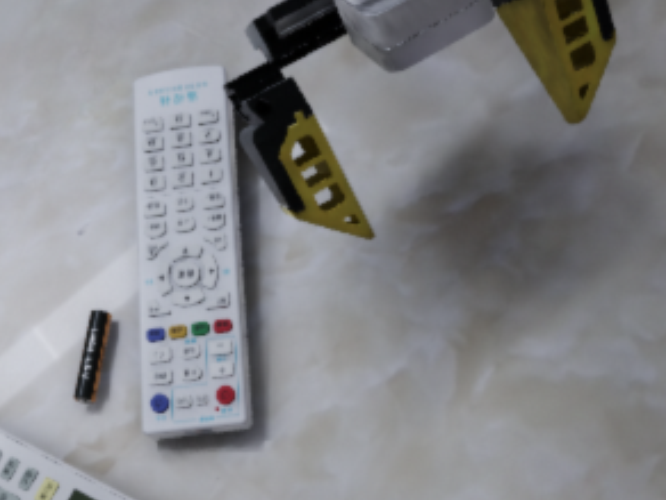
The long white remote control located at (174, 103) sits 55.6 cm from the camera.
Seen from the camera, point (493, 398) lies at a depth of 49.8 cm.
A straight line from point (493, 398) to the long white remote control located at (174, 103) would be 21.0 cm long.
Point (655, 291) has a depth from the camera of 50.7 cm.
The z-distance from the camera to point (443, 71) is 56.7 cm.
